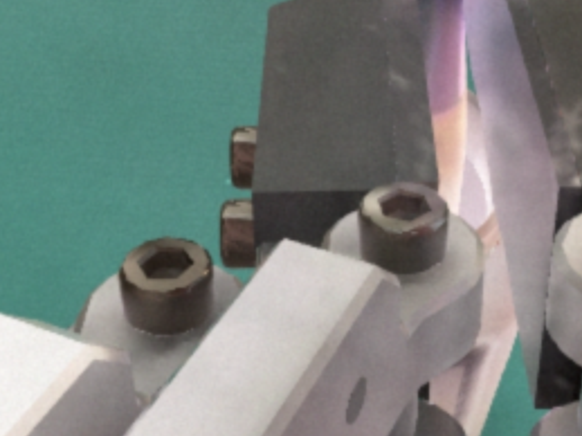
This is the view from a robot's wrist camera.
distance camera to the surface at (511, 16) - 0.094 m
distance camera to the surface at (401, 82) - 0.086 m
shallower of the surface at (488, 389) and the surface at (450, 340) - The surface at (450, 340)
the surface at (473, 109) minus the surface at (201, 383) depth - 0.115 m
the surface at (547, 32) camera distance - 0.091 m
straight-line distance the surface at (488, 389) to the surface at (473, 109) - 0.060 m
